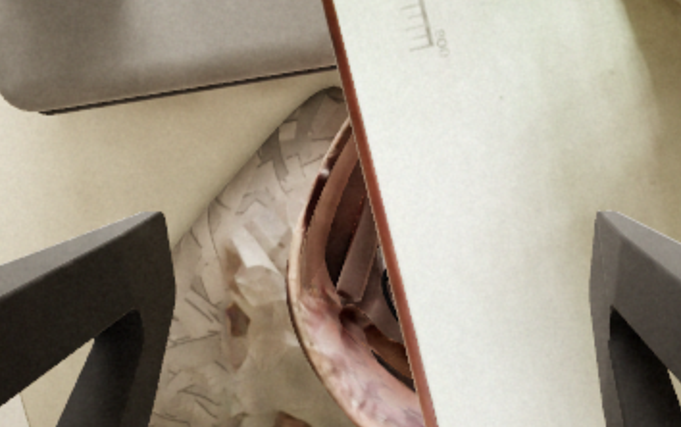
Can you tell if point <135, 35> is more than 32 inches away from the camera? yes
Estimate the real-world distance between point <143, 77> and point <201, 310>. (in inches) 12.0 inches
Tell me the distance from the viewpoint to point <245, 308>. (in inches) 46.5 inches
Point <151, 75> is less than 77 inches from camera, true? yes
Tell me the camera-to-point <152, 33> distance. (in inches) 41.2 inches
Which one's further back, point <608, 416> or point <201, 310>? point <201, 310>
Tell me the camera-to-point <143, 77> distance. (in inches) 41.9 inches
